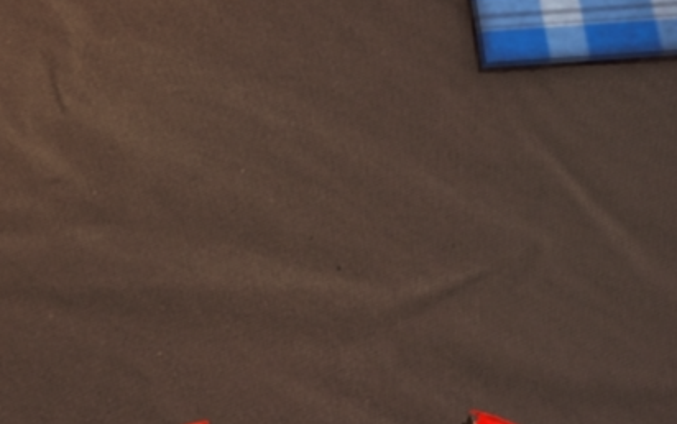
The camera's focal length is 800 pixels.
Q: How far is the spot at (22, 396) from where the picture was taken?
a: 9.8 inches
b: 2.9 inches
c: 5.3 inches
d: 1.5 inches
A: a
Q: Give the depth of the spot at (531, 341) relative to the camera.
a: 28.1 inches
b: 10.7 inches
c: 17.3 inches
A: b
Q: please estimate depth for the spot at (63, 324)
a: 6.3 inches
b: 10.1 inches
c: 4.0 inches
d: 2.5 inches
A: b
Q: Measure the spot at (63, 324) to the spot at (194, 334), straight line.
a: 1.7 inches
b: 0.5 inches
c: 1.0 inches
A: a
